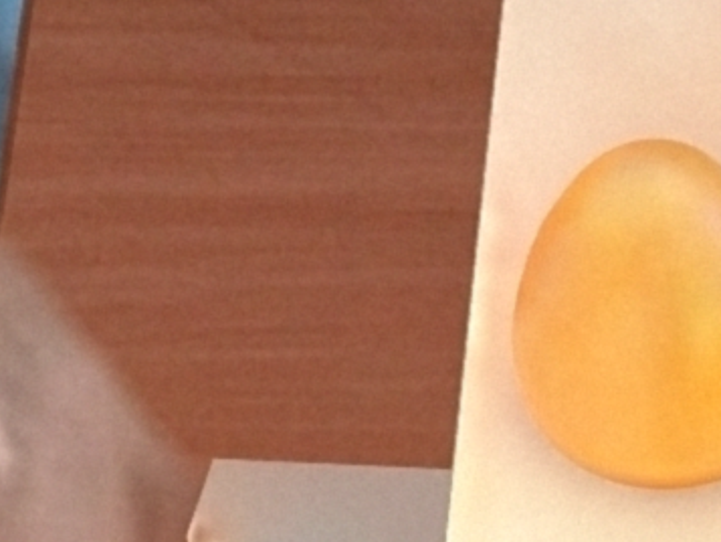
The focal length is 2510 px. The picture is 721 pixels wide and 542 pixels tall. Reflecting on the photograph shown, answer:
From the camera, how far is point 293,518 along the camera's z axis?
1.341 feet

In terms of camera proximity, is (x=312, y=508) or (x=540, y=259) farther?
(x=312, y=508)

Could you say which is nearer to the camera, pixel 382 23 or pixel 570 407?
pixel 570 407

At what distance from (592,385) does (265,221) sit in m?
0.158

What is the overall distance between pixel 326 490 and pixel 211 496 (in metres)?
0.019

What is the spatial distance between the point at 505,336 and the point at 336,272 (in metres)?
0.118

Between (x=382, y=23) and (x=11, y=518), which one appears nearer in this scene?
(x=11, y=518)

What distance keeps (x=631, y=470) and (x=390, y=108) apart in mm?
155

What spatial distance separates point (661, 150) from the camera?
269 mm

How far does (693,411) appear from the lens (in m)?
0.282

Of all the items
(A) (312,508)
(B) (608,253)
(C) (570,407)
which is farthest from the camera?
(A) (312,508)

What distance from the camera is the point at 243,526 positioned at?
0.409m

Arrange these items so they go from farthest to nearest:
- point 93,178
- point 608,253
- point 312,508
point 93,178, point 312,508, point 608,253

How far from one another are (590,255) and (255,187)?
173 millimetres

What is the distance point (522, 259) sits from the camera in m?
0.315

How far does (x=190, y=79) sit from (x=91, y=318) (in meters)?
0.048

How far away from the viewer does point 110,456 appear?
418 millimetres

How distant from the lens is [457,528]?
0.301m

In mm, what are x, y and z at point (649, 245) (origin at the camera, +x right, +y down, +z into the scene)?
(30, -3, 264)

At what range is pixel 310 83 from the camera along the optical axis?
442mm

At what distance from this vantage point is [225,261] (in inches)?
16.94

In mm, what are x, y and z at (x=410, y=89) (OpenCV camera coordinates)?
(9, -32, 439)

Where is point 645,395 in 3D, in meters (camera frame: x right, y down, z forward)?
(0.032, 0.014, 0.279)
